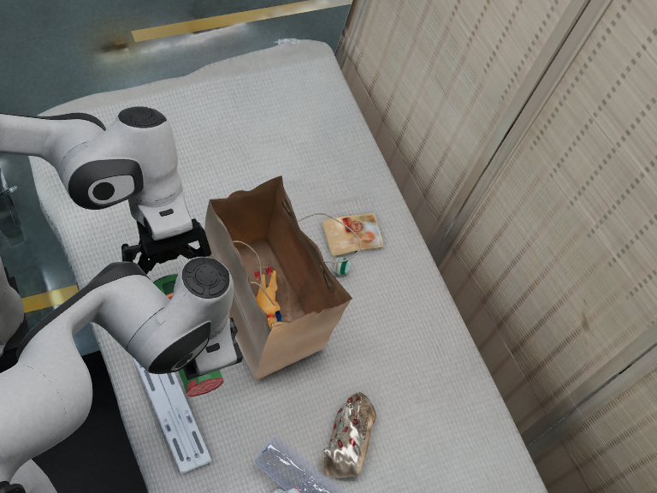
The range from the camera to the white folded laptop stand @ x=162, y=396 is 1.9 m.
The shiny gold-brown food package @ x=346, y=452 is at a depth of 1.9 m.
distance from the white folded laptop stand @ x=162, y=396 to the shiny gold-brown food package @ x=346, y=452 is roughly 0.4 m
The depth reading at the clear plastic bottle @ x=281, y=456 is 1.9 m.
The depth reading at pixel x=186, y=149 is 2.2 m.
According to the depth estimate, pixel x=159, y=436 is 1.9 m from the camera.
